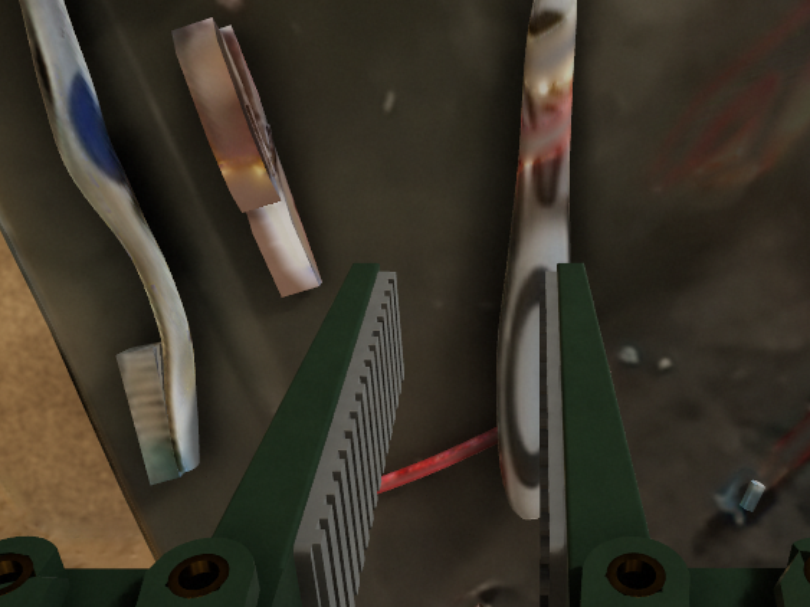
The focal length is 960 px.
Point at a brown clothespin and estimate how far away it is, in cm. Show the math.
Position in the image: (246, 156)
Edge pixels: (197, 21), (297, 292)
Size in pixels = √((297 − 197)² + (292 − 21)²) = 289 px
True size ≈ 6.1 cm
Distance from the camera = focal length × true size ÷ size in pixels = 960 × 6.1 ÷ 289 = 20.3 cm
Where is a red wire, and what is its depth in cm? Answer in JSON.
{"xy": [413, 469], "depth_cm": 22.2}
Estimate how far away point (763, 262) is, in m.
0.218
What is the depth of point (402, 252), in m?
0.218
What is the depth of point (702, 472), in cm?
22.6
